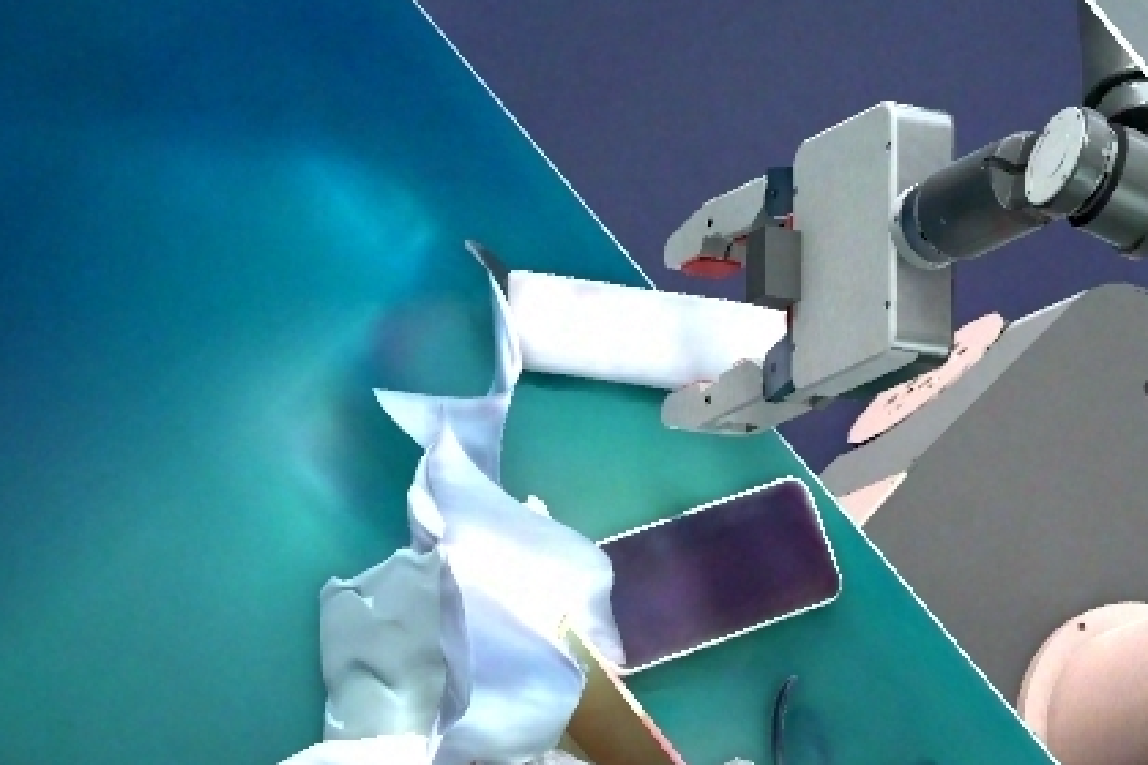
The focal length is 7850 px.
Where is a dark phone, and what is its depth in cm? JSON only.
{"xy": [733, 564], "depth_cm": 452.0}
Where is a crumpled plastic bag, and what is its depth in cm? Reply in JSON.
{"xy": [433, 703], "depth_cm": 429.2}
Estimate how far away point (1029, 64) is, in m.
5.651
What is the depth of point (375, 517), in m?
4.418
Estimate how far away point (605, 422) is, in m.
4.507
